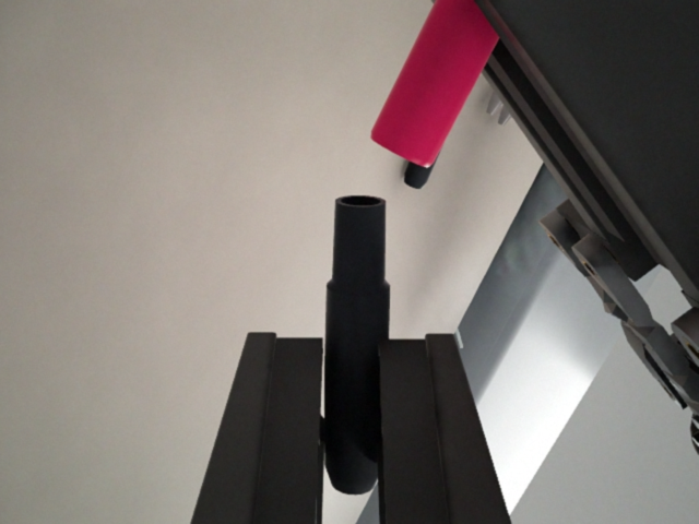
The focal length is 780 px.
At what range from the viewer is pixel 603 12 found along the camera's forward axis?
0.10 m

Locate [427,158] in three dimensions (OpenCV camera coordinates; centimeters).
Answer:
(1.2, -1.5, 11.6)

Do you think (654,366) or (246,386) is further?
(654,366)

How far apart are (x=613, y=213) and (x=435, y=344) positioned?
39 millimetres

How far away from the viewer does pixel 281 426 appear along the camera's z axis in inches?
4.32

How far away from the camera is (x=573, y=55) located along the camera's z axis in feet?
0.32

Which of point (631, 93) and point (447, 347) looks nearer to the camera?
point (631, 93)

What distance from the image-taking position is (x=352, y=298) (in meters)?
0.12

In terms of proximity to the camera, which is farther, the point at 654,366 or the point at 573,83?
the point at 654,366

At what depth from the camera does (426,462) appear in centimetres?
10.4

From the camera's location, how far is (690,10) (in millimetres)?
98

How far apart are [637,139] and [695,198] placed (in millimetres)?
12

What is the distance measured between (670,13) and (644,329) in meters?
0.07

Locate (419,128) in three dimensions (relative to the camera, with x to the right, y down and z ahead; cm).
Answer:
(1.0, -1.9, 11.4)

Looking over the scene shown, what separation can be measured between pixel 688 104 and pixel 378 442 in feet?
0.23

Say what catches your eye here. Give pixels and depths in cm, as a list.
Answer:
- black grip (359, 263): 12.0 cm
- pink writing instrument barrel (421, 95): 11.3 cm

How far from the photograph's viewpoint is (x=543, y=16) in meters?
0.10

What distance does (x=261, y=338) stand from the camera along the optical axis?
12.4 centimetres
